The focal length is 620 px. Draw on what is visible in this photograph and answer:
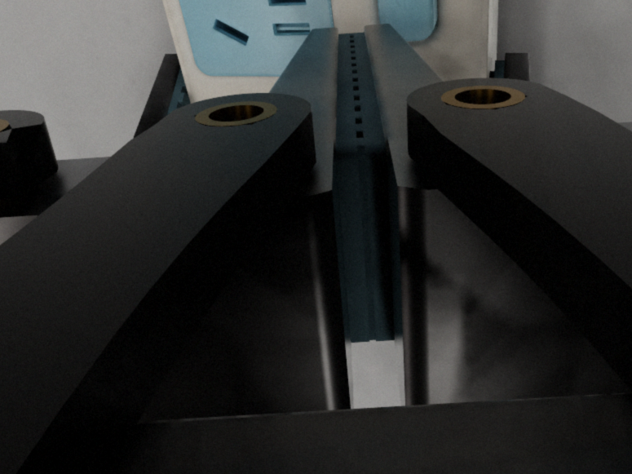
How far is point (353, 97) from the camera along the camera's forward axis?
0.231 ft

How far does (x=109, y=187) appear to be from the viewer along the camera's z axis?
3.5cm

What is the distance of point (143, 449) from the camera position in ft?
0.080

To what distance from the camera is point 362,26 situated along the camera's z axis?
124 mm

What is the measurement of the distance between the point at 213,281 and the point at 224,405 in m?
0.024

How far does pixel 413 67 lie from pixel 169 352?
0.060 m

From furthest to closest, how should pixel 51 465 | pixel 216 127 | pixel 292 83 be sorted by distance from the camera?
pixel 292 83, pixel 216 127, pixel 51 465

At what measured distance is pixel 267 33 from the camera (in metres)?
0.131

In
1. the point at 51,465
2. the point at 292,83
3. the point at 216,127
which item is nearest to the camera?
the point at 51,465

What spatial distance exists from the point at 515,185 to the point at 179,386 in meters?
0.032

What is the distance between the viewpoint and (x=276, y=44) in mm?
132

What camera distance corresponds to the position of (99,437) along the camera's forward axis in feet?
0.070

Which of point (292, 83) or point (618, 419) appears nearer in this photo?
point (618, 419)

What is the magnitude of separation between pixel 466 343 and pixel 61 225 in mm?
31

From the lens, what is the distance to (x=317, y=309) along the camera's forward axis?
4.7cm

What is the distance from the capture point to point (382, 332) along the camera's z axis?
0.212 feet

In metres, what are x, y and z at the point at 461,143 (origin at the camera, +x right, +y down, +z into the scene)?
(0.009, -0.006, 0.036)

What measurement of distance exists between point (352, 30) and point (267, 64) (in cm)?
2.2

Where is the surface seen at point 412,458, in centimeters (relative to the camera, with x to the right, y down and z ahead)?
(0.4, 0.8, 2.3)

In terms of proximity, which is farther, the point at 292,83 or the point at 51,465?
the point at 292,83

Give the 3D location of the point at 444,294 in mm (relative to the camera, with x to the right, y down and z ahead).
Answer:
(10, 4, 46)

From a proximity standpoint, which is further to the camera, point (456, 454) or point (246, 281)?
point (246, 281)
